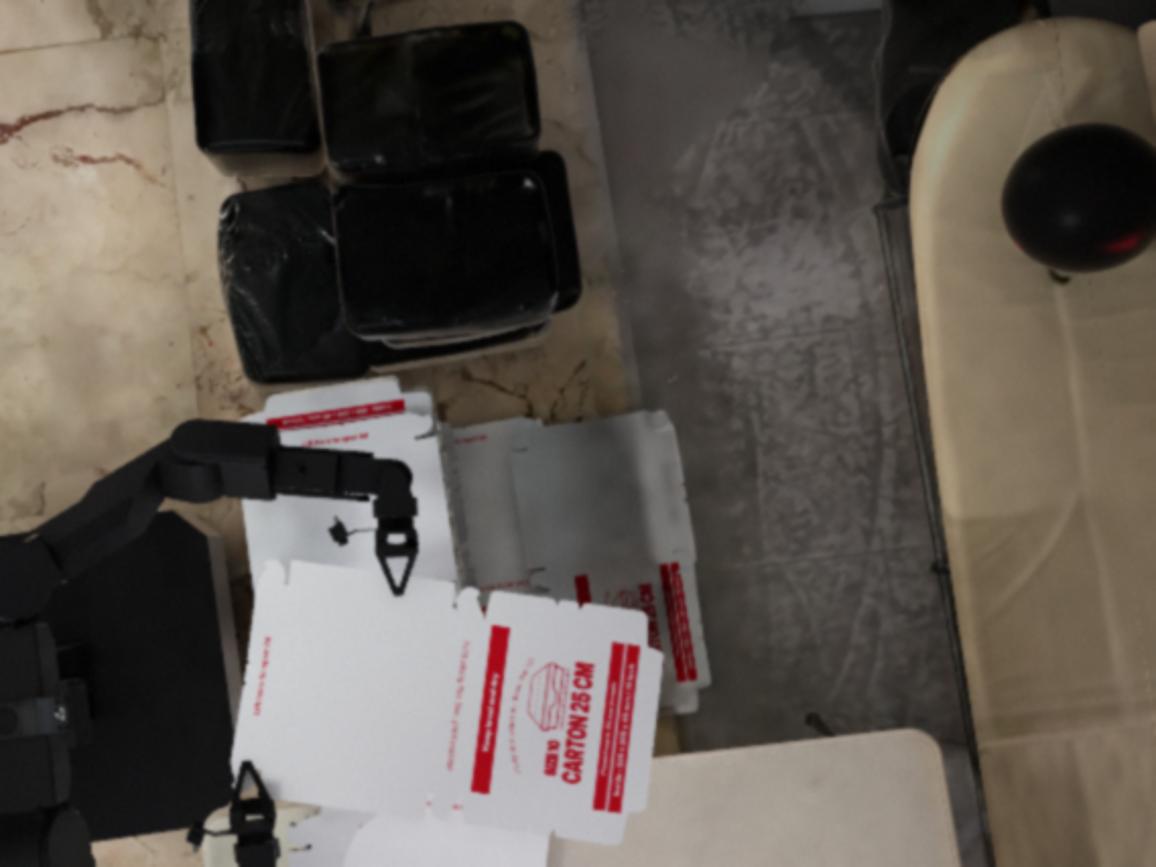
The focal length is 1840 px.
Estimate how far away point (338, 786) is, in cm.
284.2
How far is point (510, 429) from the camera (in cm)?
383.3
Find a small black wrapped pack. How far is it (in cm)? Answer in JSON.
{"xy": [257, 29], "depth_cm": 375.6}
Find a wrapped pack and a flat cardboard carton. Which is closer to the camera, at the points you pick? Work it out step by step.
Wrapped pack: at (447, 84), depth ~ 327.1 cm
Flat cardboard carton: at (389, 677), depth ~ 286.3 cm
Compare the depths: 286.3 < 327.1
Closer: flat cardboard carton
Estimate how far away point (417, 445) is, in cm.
332.6
